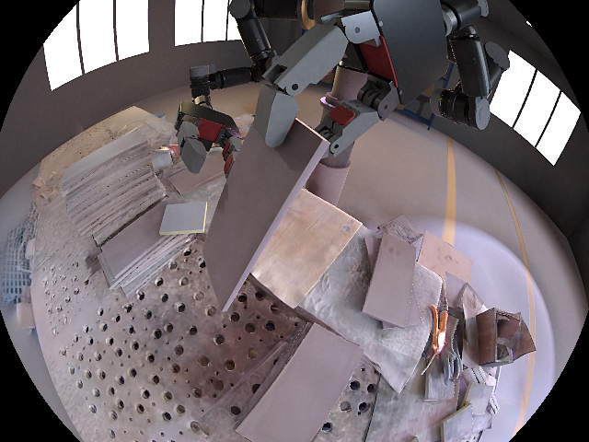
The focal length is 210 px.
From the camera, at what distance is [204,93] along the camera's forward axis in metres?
0.52

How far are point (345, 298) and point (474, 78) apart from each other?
551 mm

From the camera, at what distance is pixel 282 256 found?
537mm

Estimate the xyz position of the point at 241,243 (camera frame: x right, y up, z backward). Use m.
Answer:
(-0.061, -0.026, -0.237)

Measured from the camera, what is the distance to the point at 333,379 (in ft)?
1.04

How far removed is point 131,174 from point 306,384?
622mm

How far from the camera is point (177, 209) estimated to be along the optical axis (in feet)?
1.67

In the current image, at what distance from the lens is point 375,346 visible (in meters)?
0.40

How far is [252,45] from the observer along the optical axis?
509 mm

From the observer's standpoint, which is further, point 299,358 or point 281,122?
point 299,358

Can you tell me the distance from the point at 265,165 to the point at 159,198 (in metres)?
0.52

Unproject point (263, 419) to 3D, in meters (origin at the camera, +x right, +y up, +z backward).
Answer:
(-0.054, -0.347, -0.252)

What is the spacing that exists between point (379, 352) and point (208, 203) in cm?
63.4

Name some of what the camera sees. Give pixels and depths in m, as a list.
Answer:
- brown scrap box (503, 324): 0.361 m
- flat rectangular slab (272, 189): 0.196 m
- grey mat (402, 355): 0.386 m

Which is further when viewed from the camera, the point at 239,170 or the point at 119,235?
the point at 119,235

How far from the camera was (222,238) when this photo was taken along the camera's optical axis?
28.0 cm

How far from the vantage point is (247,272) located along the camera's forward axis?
0.771 ft
